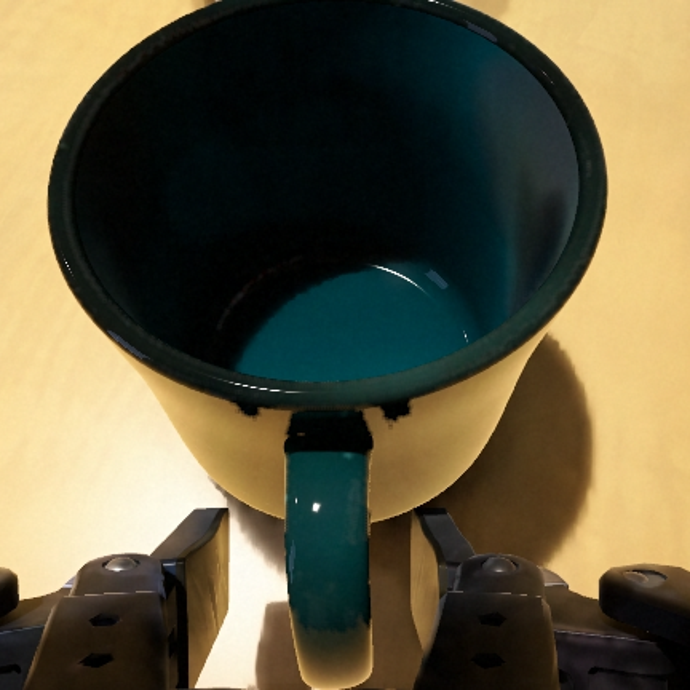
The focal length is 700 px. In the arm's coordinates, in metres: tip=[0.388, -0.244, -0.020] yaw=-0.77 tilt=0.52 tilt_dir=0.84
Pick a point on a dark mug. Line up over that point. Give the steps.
Dark mug: pixel (419, 184)
Spot straight below the gripper: (324, 574)
Error right in the picture ≈ 0.026 m
Error up in the picture ≈ 0.101 m
Picture right, in the arm's axes = (cos(yaw), sin(yaw)) = (cos(-0.77), sin(-0.77)) = (0.718, -0.696)
Picture up, in the arm's axes = (-sin(yaw), cos(yaw)) = (0.696, 0.718)
Move = error right * picture right + error up * picture up = 0.026 * (0.718, -0.696) + 0.101 * (0.696, 0.718) = (0.089, 0.054) m
Goal = tip + move = (0.388, -0.244) + (0.089, 0.054) = (0.477, -0.190) m
Length of the move = sqrt(0.089^2 + 0.054^2) = 0.104 m
Already lined up (within 0.02 m)? 0.104 >= 0.02, so no
